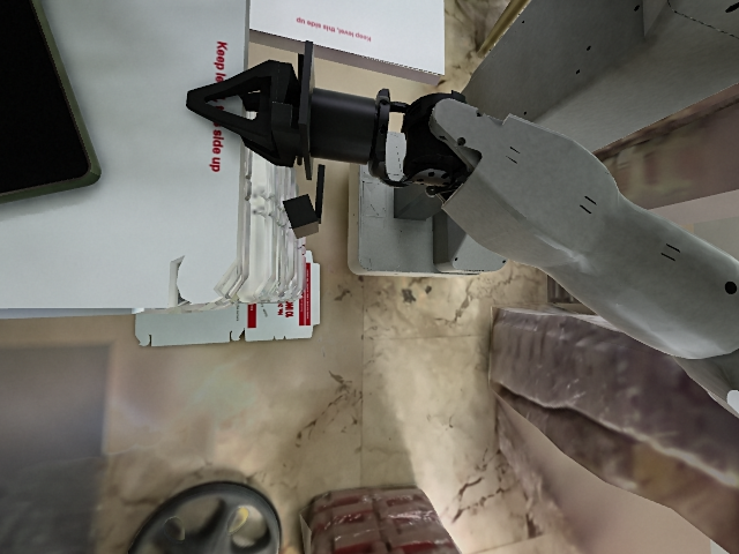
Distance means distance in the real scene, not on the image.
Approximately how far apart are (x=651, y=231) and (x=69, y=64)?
481 mm

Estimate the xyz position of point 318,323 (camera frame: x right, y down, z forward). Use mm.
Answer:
(-201, 184, 1112)

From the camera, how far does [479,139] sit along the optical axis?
229 mm

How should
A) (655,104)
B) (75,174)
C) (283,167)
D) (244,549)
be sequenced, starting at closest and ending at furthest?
(75,174), (655,104), (283,167), (244,549)

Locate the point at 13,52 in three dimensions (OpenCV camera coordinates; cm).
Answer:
(-25.1, -15.9, 20.1)

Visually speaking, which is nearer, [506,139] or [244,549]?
[506,139]

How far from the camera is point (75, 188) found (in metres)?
0.213

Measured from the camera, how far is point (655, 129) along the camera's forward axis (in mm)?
1040

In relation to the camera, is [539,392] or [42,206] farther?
[539,392]

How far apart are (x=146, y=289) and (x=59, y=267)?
5.8cm

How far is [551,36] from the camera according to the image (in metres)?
0.350

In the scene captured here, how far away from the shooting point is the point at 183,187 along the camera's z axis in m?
0.229

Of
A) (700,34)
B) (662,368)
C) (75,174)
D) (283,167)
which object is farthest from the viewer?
(662,368)

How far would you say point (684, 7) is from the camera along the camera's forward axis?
218 mm

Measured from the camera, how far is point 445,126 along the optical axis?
0.229 meters

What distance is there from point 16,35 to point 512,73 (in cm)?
52.9

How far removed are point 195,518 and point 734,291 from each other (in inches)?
54.81

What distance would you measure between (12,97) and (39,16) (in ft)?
0.212

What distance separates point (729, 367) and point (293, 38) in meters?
0.639

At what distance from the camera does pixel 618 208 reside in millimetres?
234

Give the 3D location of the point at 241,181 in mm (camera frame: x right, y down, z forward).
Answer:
(-112, -85, 248)

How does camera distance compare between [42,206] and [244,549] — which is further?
[244,549]

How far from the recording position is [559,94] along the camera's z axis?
0.336 metres
